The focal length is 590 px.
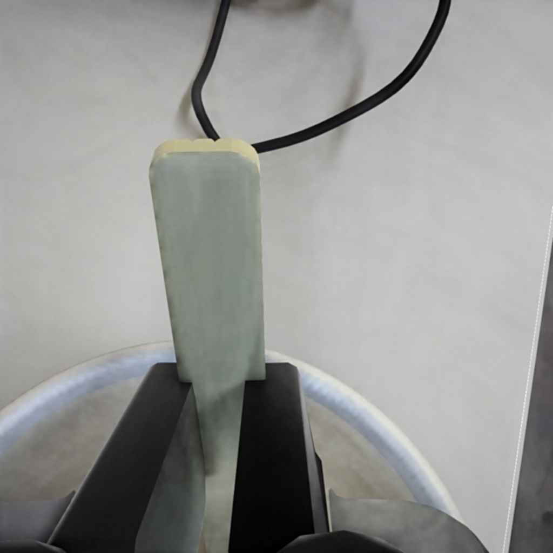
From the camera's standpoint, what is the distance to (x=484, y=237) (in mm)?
223

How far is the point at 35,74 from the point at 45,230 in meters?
0.071

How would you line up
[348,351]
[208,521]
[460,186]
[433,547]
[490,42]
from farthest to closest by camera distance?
1. [490,42]
2. [460,186]
3. [348,351]
4. [208,521]
5. [433,547]

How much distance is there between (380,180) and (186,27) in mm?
107

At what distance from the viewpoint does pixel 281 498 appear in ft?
0.150

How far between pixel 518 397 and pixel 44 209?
18.6 cm

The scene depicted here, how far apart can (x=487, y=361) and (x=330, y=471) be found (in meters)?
0.100

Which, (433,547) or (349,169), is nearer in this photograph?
(433,547)

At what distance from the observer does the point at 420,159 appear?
23.3 centimetres

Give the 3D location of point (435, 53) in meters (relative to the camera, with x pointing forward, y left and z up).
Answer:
(0.249, -0.067, 0.094)

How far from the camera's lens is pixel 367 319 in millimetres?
212

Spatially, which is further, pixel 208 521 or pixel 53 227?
pixel 53 227

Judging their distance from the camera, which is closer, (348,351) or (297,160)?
(348,351)

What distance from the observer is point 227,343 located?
0.064m

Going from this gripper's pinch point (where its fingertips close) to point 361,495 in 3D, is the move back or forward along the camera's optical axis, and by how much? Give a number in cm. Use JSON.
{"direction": "forward", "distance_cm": 4.3}

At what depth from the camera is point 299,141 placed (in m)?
0.210

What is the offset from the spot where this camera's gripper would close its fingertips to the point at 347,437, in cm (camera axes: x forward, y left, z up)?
(2.4, -1.8, -0.7)

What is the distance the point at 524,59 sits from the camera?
0.249 metres

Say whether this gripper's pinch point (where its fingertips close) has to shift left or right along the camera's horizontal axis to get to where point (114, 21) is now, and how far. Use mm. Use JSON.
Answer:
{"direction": "left", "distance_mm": 63}

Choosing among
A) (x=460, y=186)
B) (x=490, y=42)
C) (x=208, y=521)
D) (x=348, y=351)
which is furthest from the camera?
(x=490, y=42)

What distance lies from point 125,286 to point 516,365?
5.61 inches

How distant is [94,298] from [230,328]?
0.163m

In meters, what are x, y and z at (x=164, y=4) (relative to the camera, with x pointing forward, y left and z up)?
(0.256, 0.049, 0.118)

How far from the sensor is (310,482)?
0.160 feet

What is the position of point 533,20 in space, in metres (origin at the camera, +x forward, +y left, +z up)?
(0.255, -0.111, 0.111)

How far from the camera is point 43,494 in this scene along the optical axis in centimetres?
11.4

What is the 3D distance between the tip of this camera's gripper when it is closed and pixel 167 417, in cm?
2.1
